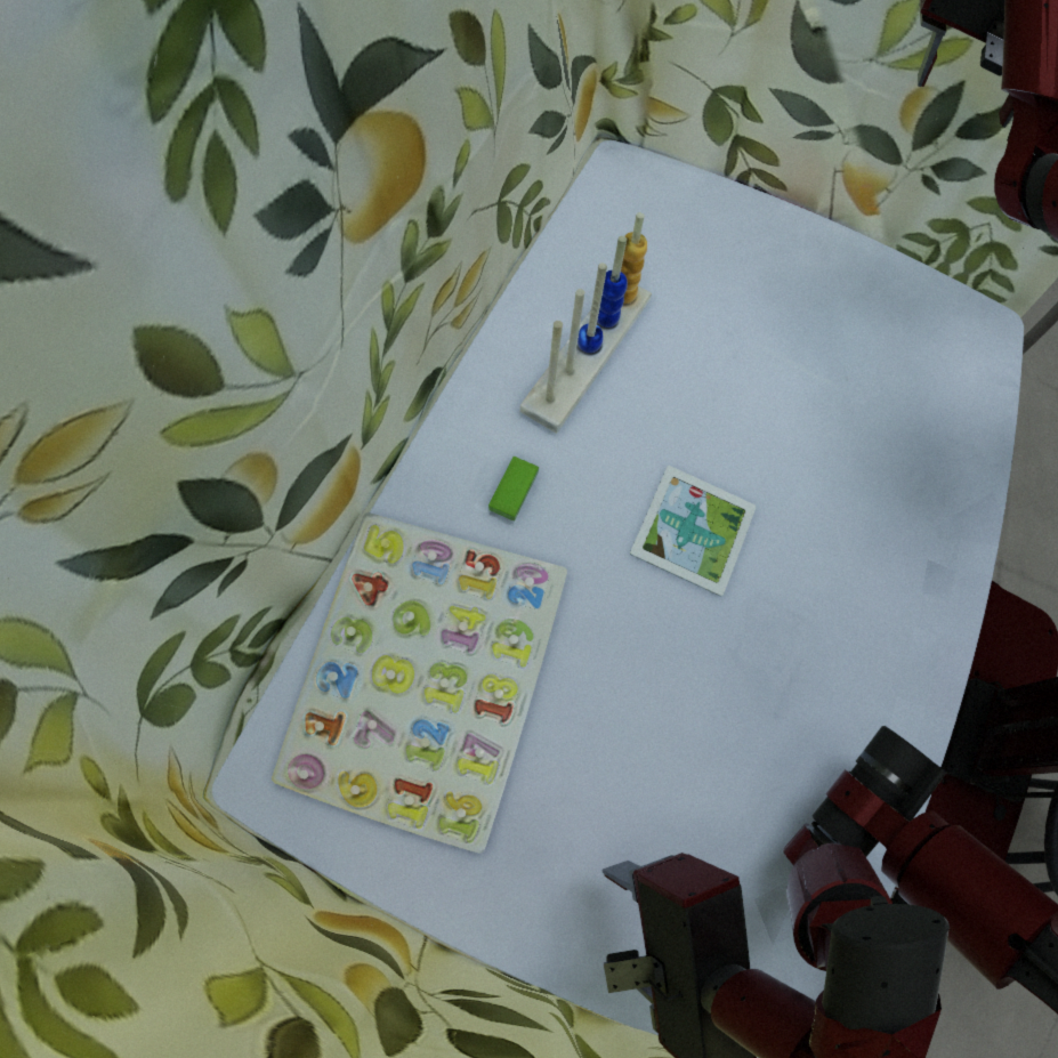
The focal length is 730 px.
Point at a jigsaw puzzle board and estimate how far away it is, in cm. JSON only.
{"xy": [720, 586], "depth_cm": 69.0}
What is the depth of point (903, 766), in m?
0.490
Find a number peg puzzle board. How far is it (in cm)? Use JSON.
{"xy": [434, 648], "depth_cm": 68.2}
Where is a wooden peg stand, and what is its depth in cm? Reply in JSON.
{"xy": [540, 403], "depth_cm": 76.2}
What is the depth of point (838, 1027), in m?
0.236
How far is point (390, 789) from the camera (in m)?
0.634
